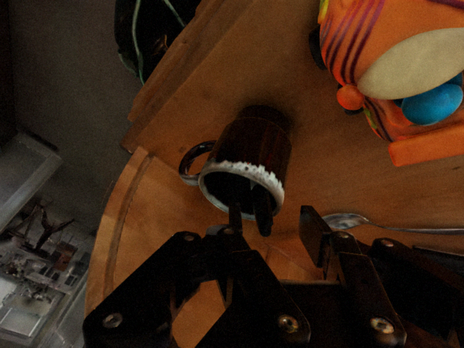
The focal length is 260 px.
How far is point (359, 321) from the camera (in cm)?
7.1
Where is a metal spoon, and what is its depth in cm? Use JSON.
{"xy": [336, 219], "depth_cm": 34.8}
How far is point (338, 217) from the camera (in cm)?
34.4
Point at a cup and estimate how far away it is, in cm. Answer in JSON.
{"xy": [246, 157], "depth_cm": 19.4}
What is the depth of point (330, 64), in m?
0.141
